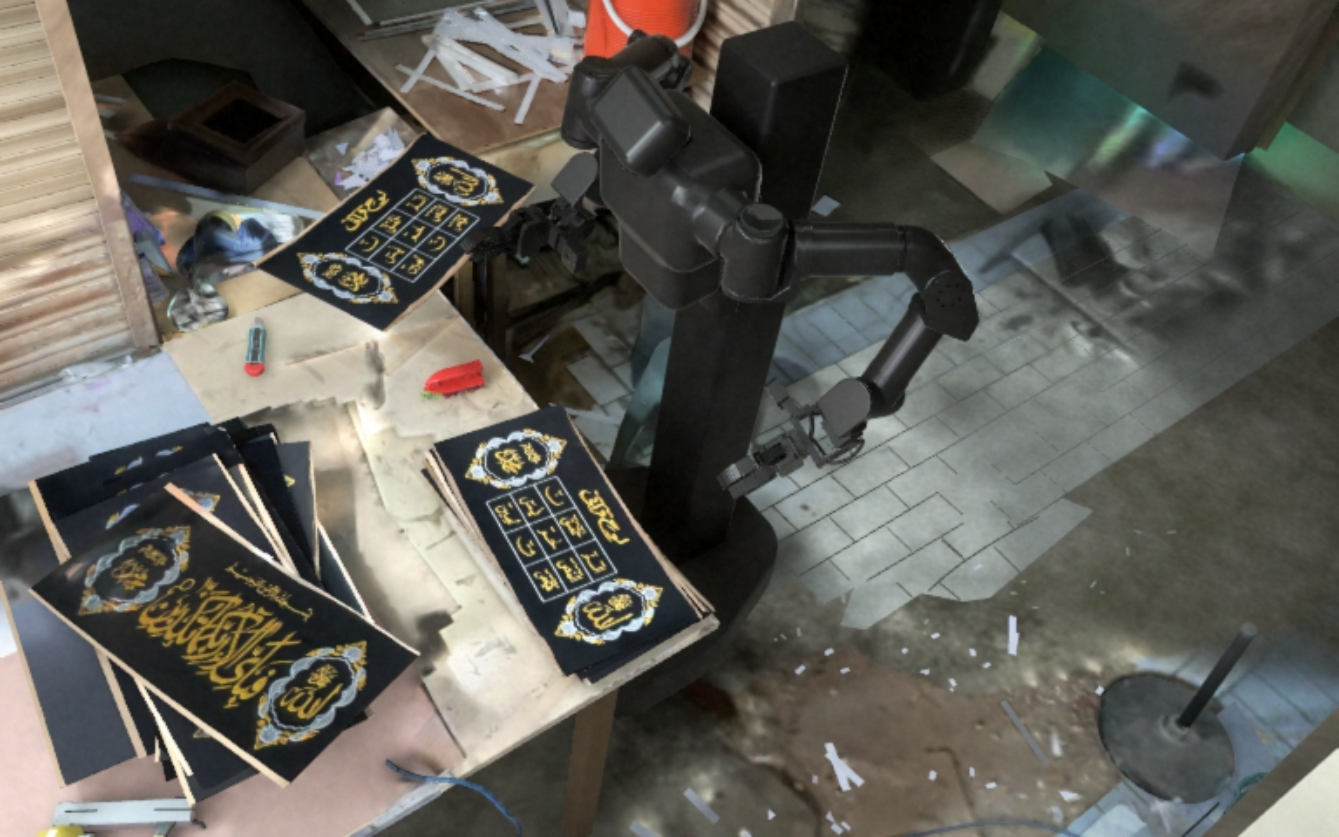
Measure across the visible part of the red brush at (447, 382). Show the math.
Actual span ≈ 11.5 cm
Endpoints: (423, 389), (481, 374)
Span in pixels = √((481 - 423)² + (389 - 374)²) = 60 px
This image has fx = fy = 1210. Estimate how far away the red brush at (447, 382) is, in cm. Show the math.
Depth = focal length · actual span / span in pixels = 1210 · 11.5 / 60 = 231.9 cm
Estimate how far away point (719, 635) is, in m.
2.715
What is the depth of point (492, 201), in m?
2.375
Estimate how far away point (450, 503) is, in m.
2.161
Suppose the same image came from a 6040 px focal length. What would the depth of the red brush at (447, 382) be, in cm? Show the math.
Depth = focal length · actual span / span in pixels = 6040 · 11.5 / 60 = 1157.7 cm
